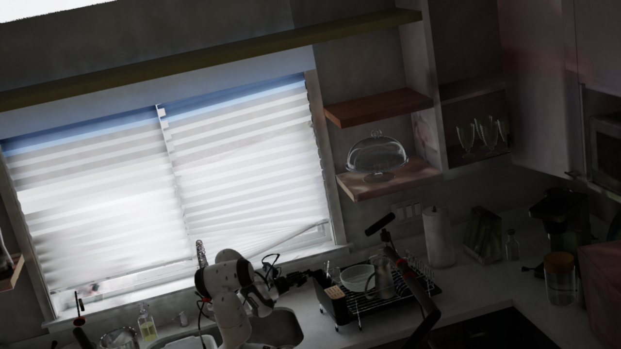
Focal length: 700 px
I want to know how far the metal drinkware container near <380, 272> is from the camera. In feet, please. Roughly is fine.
10 feet.

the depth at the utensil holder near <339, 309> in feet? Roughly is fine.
10 feet.

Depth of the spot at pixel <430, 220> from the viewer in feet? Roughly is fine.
11 feet.

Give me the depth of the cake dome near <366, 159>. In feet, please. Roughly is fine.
10 feet.

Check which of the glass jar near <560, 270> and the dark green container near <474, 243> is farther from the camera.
The dark green container.

